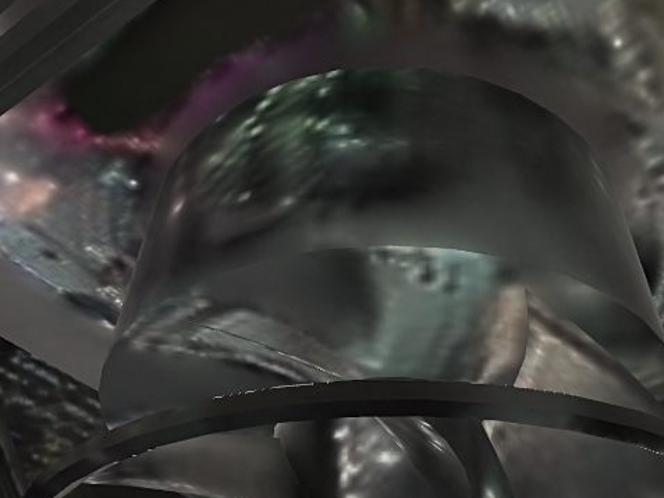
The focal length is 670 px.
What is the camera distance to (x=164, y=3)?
9.3 centimetres

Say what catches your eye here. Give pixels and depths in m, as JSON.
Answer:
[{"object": "black cooling fan", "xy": [446, 308], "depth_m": 0.080}]

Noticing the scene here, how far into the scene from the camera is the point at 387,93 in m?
0.093

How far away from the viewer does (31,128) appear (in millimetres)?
109

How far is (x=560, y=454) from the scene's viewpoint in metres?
0.081

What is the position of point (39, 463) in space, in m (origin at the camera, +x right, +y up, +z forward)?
(-0.068, -0.050, 0.154)

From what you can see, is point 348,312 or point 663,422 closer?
point 663,422

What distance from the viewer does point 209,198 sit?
9.0 centimetres

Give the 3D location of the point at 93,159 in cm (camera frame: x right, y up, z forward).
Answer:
(-3.9, 1.5, 11.3)

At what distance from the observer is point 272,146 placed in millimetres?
90

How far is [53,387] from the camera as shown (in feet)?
0.544

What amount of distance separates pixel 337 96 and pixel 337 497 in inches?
2.10

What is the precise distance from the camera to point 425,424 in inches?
2.37

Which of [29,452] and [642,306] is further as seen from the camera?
[29,452]

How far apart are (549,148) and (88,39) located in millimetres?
64

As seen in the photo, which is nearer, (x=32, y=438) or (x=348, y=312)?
(x=348, y=312)

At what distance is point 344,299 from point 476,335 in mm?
18

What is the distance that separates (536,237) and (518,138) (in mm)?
19
